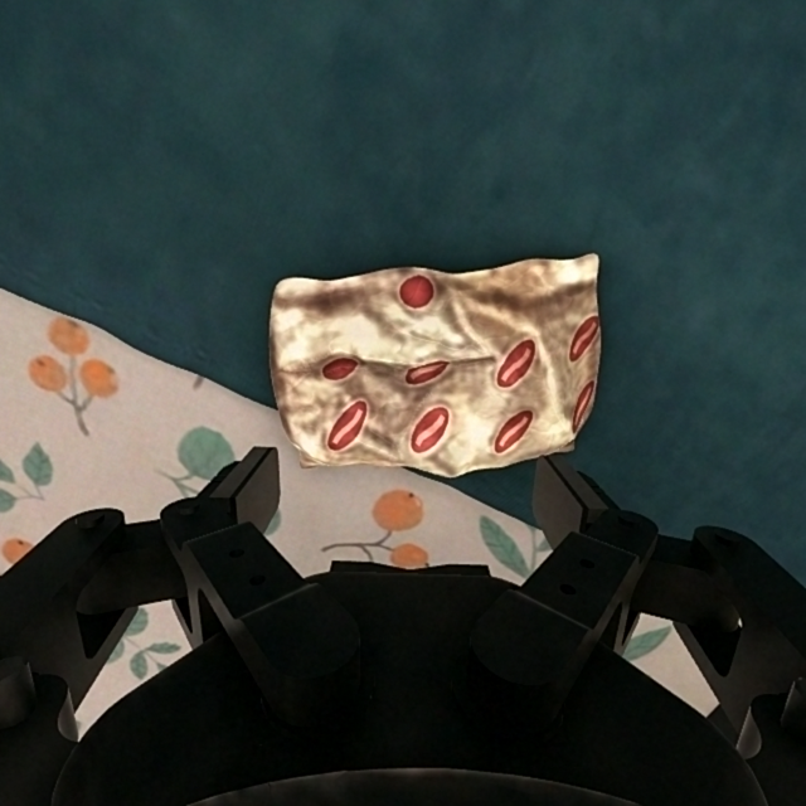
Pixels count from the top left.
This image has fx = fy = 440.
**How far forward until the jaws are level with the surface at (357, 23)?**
About 7.9 cm.

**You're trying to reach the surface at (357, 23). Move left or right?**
Left.

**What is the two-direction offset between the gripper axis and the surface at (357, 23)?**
Left by 2.1 cm, then up by 16.5 cm.

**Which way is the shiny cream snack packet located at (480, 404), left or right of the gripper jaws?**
Right.

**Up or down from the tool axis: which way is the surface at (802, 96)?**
Up.

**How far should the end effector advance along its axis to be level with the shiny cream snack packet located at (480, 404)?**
About 5.1 cm.

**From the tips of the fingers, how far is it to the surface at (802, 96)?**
About 23.0 cm.

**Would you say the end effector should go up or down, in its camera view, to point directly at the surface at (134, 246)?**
Up.

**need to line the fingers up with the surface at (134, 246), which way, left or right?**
Left.

